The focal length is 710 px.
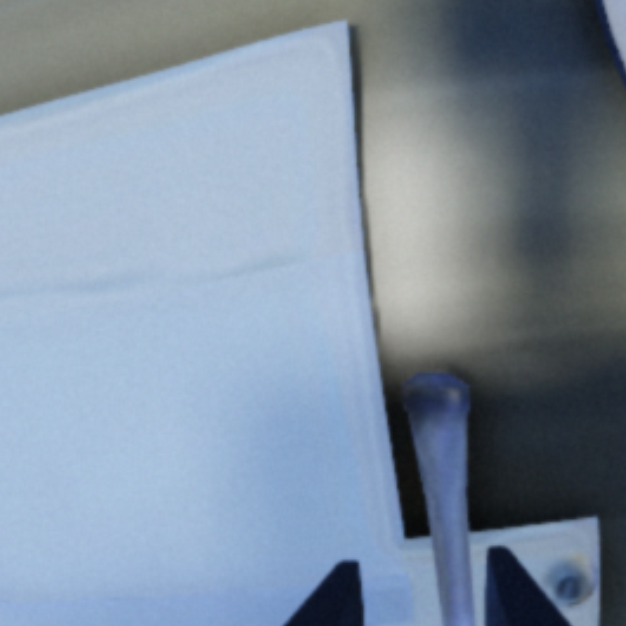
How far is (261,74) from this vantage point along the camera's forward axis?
12.0 centimetres

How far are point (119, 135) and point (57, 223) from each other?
2.1 cm

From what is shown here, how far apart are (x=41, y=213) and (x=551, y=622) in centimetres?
11.3

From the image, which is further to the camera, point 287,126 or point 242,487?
point 242,487

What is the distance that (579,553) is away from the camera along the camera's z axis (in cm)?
13.3

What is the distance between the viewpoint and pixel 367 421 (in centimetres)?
13.3

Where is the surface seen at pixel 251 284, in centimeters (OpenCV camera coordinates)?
(-1.1, -0.5, 13.0)

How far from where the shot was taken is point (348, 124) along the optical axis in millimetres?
120

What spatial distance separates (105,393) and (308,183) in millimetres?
60

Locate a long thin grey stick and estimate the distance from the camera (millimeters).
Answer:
[438, 431], 129 millimeters

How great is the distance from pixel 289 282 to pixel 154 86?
0.044m

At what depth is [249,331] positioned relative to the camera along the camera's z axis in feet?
0.435

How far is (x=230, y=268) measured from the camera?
5.04 inches

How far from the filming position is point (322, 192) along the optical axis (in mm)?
123

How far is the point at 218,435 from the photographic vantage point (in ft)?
0.457

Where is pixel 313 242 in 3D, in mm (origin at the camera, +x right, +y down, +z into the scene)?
(0, -12, 125)
